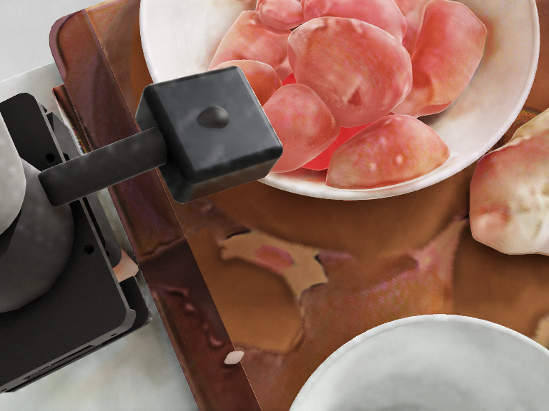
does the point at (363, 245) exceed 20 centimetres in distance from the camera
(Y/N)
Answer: Y
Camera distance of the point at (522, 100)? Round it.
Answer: Approximately 33 centimetres.
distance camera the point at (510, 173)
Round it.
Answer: I'd estimate 34 centimetres.
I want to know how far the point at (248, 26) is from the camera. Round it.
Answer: Maybe 35 centimetres.
